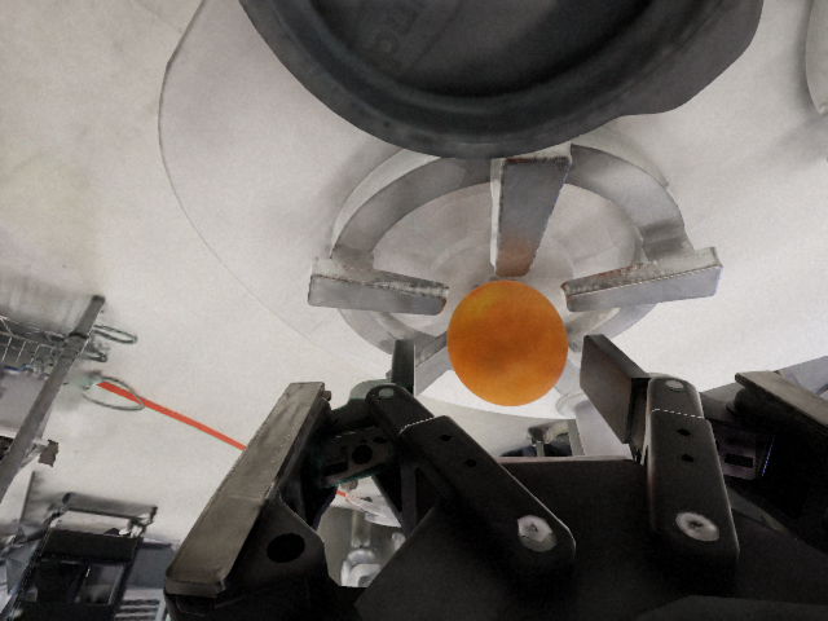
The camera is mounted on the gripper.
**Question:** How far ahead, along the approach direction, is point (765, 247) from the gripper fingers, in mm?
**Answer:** 12 mm

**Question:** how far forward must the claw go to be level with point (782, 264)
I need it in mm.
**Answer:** 18 mm

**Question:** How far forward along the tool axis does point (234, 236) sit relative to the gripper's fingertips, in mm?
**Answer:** 9 mm

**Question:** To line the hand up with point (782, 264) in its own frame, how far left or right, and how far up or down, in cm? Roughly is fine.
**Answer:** Right: 12 cm, up: 3 cm

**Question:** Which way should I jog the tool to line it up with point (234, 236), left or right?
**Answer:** Left

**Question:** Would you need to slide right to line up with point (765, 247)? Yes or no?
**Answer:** Yes

